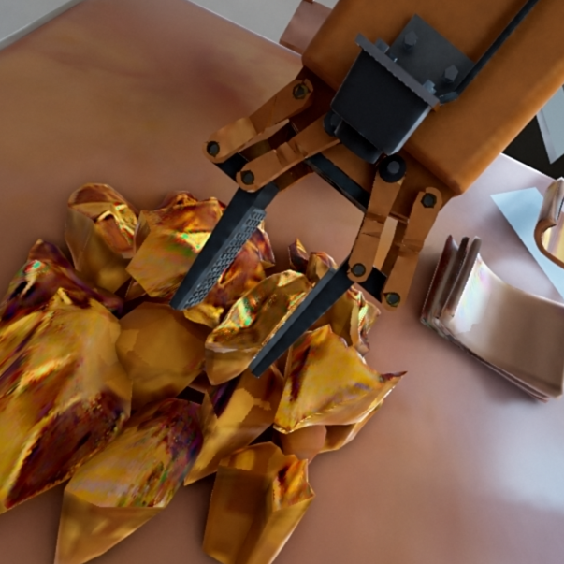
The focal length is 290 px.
[request] Let me know the depth of the angular amber chunk at [247, 511].
[reply] 17 cm
[request] Let me know the depth of the surface at [340, 29].
[reply] 10 cm
[request] Let me know the depth of the surface at [265, 306].
[reply] 20 cm
[request] Let me know the depth of the surface at [180, 219].
[reply] 18 cm
